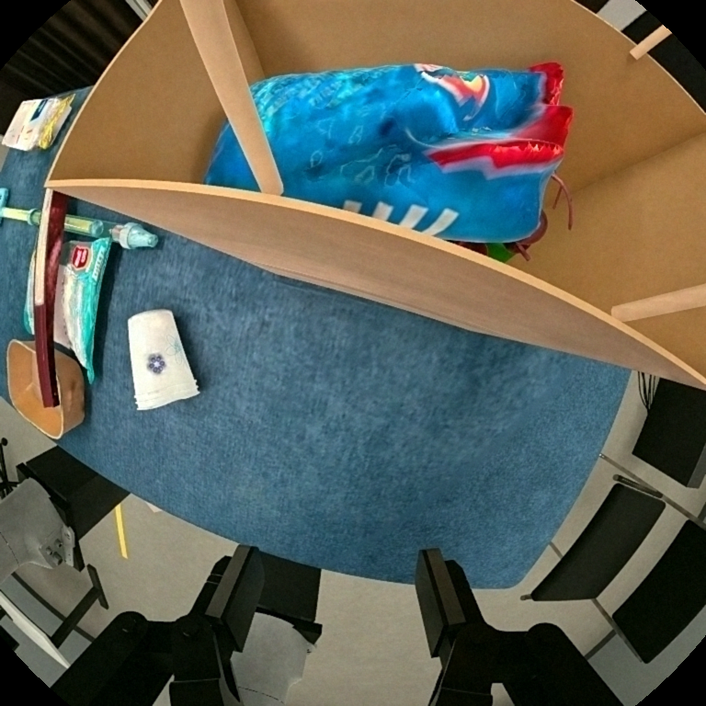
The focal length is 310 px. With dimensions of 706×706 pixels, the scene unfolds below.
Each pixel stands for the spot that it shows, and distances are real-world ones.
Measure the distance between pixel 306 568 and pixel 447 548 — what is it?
0.30 metres

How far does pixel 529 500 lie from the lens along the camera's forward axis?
13.37 inches

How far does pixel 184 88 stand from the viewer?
67 millimetres

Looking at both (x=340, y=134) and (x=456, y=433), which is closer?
(x=340, y=134)

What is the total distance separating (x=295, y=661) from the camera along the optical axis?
1.014 feet

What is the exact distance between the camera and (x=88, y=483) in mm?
428

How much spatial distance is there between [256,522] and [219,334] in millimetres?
239

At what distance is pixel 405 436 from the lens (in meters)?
0.33

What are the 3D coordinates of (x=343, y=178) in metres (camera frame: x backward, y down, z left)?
(-0.069, -0.043, 0.002)

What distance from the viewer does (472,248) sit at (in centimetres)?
14.2

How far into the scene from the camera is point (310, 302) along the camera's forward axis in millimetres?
305

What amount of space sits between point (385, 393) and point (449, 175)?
271mm

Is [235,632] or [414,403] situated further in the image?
[414,403]

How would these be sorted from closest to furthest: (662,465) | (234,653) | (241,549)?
(241,549), (234,653), (662,465)

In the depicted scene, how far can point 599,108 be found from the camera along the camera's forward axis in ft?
0.24

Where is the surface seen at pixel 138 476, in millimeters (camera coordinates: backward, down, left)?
(-338, 172, 299)

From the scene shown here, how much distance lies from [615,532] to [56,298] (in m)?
1.44
